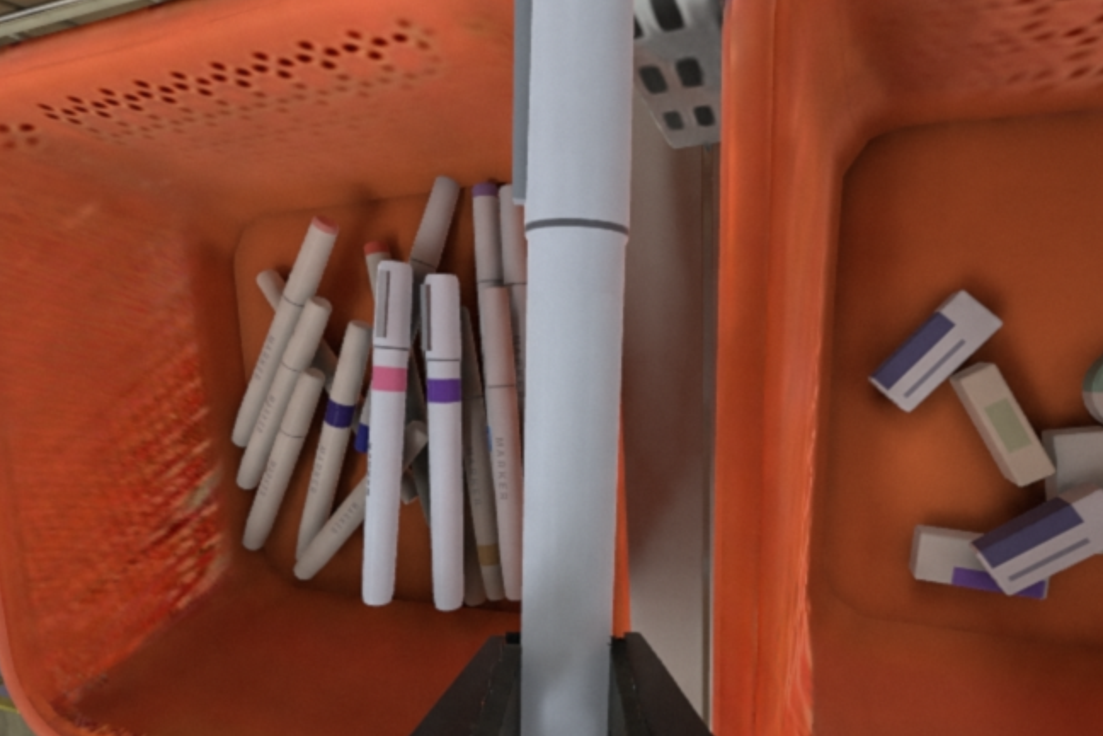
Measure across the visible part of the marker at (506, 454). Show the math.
Actual size ≈ 12.7 cm
Endpoints: (494, 288), (518, 599)
Size in pixels = sqrt((518 - 494)^2 + (599 - 288)^2) = 312 px
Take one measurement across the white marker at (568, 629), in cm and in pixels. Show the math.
Actual size ≈ 1.3 cm
Endpoints: (521, 628), (611, 630)
Size in pixels = sqrt((611 - 521)^2 + (630 - 628)^2) = 90 px
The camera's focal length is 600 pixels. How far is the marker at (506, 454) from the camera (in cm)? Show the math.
Depth = focal length * actual size / size in pixels = 600 * 12.7 / 312 = 24.4 cm
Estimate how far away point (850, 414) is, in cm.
22.2
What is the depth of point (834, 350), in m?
0.220
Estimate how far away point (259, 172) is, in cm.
25.2
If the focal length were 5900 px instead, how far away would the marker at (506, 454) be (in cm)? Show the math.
Depth = focal length * actual size / size in pixels = 5900 * 12.7 / 312 = 240.2 cm
